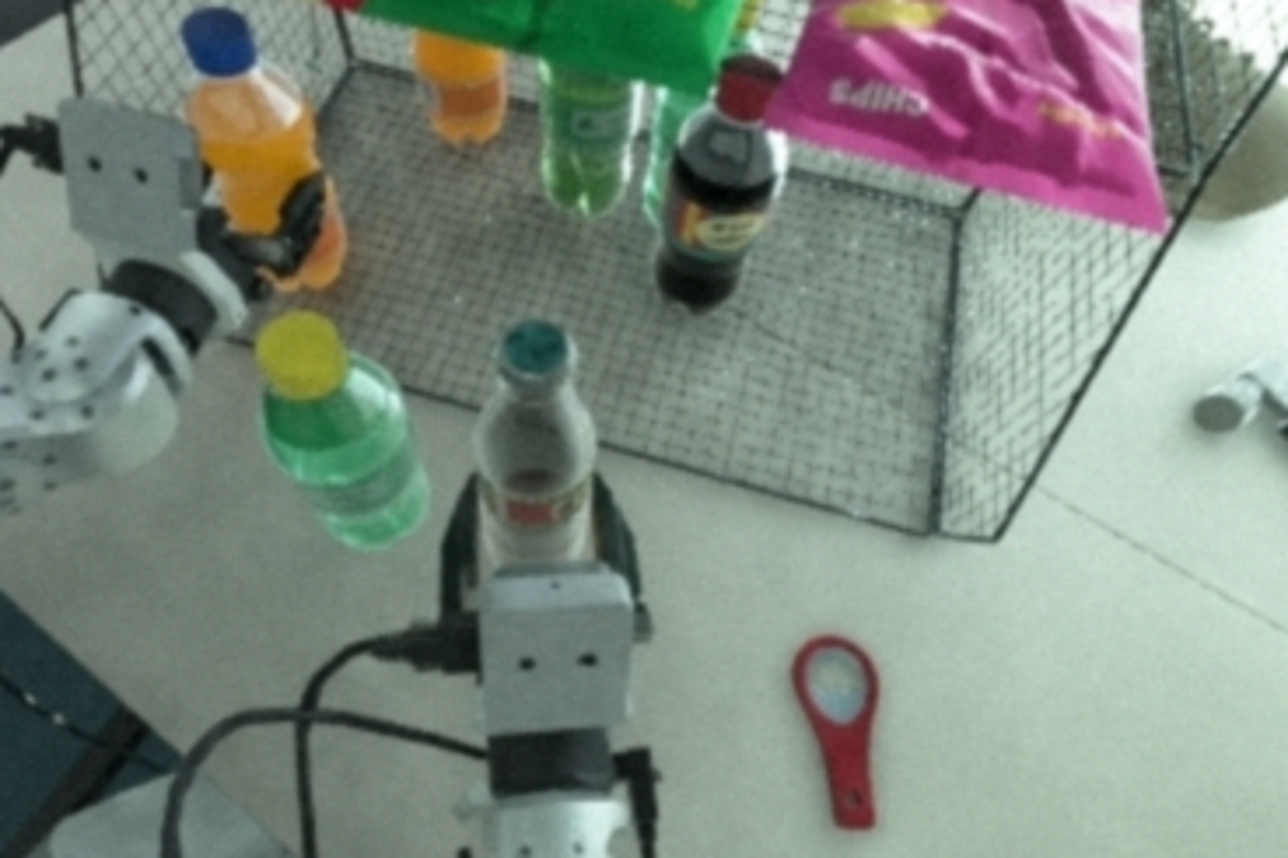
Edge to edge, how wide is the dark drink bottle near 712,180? roughly 2.4 in
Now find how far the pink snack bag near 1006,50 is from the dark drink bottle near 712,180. roughly 5.5 in
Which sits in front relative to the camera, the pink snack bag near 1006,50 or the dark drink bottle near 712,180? the pink snack bag
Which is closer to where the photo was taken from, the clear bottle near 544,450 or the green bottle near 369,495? the clear bottle
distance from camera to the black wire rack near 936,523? roughly 17.4 in
